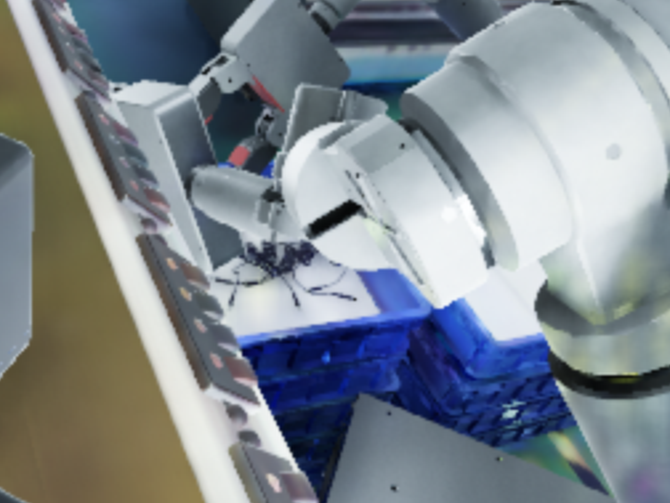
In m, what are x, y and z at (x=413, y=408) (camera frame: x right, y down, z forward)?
(0.169, 0.354, 1.730)

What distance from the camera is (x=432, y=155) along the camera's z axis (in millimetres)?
259

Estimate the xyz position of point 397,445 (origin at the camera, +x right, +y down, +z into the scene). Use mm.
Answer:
(101, 331, 1300)

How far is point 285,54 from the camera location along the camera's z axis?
3.376 feet

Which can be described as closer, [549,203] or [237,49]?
[549,203]

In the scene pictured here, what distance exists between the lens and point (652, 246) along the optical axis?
0.29 metres

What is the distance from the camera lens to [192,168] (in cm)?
66.6

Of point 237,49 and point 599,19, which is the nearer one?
point 599,19

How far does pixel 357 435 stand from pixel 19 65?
1.11 m

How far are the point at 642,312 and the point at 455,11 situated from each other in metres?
0.91

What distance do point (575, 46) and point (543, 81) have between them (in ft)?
0.05

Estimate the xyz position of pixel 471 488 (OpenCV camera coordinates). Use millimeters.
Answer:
(220, 393, 1285)

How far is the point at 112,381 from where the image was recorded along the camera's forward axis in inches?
6.99

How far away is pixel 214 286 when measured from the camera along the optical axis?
4.412 ft

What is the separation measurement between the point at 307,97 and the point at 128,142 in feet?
0.90

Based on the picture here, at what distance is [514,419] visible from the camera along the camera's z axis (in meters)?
1.80

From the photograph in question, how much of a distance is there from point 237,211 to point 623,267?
352 mm

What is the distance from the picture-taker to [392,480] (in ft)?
4.09

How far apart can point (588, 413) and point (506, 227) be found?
0.11 meters

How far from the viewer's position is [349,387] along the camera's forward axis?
1410 mm
